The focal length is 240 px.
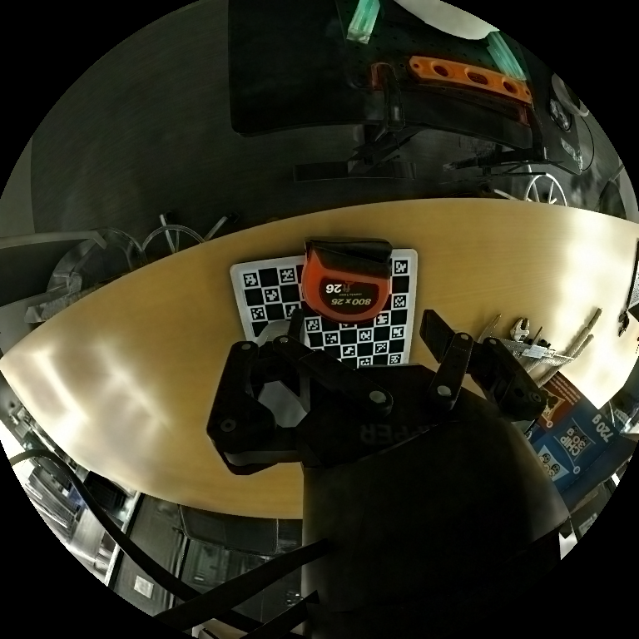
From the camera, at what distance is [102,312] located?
0.260 m

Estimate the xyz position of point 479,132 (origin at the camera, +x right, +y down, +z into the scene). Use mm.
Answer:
(210, -245, 187)

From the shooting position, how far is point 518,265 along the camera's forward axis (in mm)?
234

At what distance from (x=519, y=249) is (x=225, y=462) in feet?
1.208

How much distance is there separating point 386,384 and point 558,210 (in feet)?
1.285

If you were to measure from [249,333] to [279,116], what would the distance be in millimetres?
260

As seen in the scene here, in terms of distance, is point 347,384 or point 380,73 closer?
point 347,384

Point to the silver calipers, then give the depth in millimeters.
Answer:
(533,344), 276 millimeters

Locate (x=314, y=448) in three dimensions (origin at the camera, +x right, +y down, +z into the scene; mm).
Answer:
(-2, 39, 63)

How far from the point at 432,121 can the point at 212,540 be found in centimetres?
142.8

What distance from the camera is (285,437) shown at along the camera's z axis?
74mm

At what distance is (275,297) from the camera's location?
25.0cm

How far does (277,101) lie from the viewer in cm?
18.4

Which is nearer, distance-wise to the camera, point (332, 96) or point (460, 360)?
point (460, 360)

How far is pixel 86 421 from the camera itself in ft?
1.388

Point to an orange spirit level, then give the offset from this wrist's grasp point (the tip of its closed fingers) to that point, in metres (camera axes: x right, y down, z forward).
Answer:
(429, 76), offset (0.091, -0.264, -0.032)

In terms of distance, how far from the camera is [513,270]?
0.781ft

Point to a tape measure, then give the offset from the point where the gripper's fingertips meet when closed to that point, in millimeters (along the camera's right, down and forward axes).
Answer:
(352, 292), offset (-4, -17, 26)

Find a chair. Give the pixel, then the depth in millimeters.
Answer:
(105, 255), 472 millimeters

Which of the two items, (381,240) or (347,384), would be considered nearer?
(347,384)

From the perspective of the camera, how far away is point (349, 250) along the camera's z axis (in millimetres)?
189
